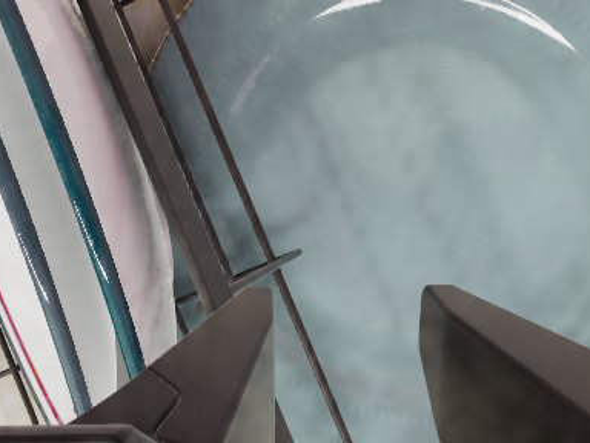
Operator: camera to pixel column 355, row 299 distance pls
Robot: 294 mm
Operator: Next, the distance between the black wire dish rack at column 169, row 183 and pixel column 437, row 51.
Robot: 160 mm
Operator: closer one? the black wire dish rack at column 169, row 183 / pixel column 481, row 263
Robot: the black wire dish rack at column 169, row 183
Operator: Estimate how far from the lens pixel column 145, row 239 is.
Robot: 156 mm
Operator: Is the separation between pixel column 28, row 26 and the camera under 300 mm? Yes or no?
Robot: yes
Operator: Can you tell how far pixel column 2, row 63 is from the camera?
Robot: 152 mm
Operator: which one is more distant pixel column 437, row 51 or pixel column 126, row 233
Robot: pixel column 437, row 51
